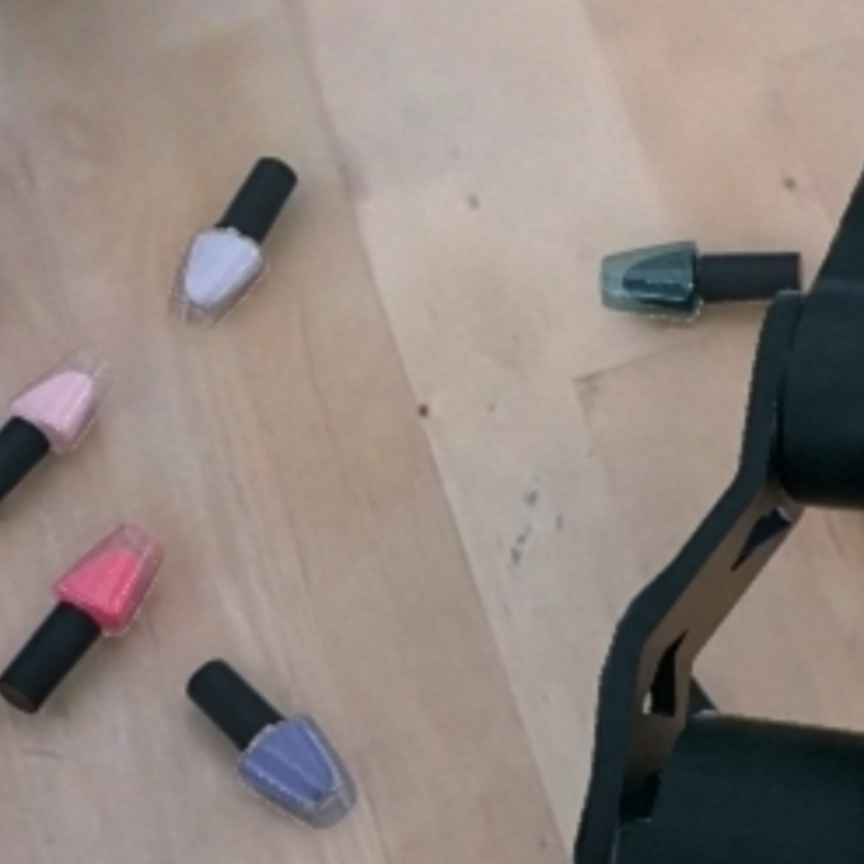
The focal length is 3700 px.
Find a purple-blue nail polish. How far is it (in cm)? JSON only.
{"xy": [316, 781], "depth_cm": 102.3}
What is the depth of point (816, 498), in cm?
63.4
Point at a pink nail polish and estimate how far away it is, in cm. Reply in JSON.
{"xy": [120, 592], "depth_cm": 107.3}
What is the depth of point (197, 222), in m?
1.19
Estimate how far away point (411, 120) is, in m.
1.21
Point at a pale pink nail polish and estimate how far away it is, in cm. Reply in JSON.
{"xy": [57, 407], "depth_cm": 111.8}
